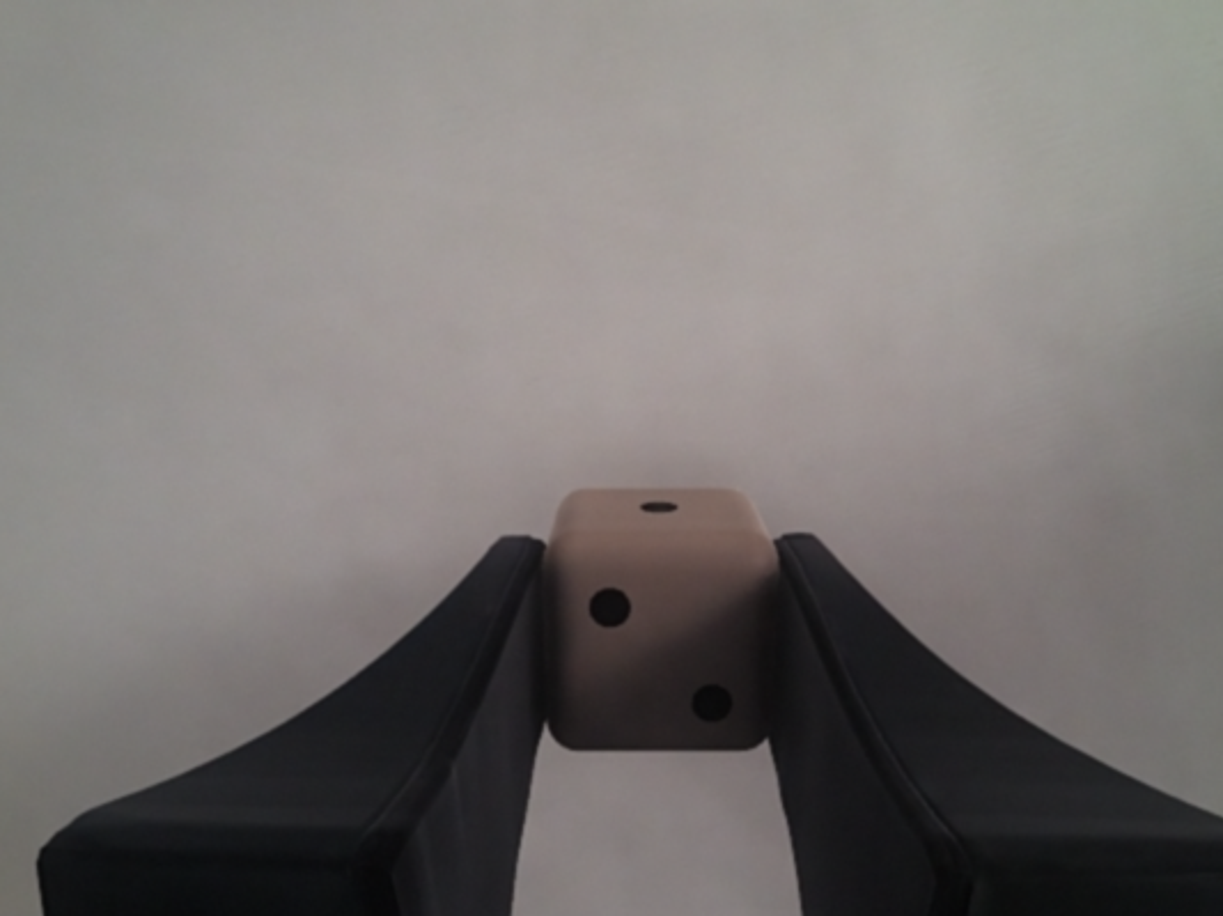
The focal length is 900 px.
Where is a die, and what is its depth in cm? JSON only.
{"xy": [684, 586], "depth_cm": 11.0}
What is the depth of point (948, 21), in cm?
17.0
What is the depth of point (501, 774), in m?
0.093
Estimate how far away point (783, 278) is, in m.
0.178
